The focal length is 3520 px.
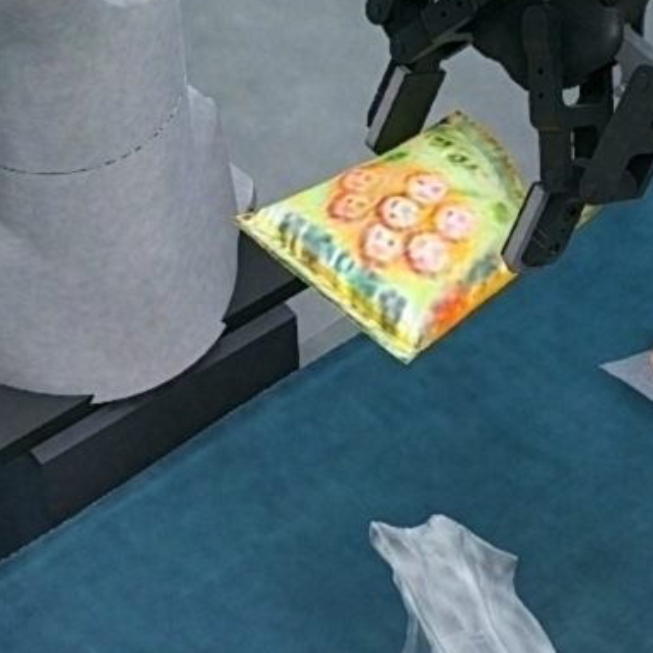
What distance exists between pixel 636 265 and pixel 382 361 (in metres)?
0.130

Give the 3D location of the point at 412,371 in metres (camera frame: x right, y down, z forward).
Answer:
(0.039, 0.021, 1.595)

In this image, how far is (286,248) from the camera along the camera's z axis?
1329mm

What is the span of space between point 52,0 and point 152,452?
300mm

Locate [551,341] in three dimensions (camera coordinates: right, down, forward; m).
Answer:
(0.102, 0.007, 1.604)

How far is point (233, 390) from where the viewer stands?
162.9 cm

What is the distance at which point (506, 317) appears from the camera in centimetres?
161.3

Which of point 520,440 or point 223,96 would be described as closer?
point 520,440

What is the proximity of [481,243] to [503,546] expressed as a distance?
10.06 inches

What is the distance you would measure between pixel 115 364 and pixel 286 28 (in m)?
1.209

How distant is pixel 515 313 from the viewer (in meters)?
1.614

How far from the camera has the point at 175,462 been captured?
1568mm

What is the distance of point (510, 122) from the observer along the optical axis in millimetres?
2685

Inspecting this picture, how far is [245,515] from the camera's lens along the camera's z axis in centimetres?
154.9

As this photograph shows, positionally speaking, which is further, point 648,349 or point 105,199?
point 648,349

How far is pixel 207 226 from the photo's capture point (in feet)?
5.183

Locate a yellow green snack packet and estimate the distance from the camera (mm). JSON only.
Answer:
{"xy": [445, 187], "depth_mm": 1333}

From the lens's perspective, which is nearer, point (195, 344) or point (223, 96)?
point (195, 344)
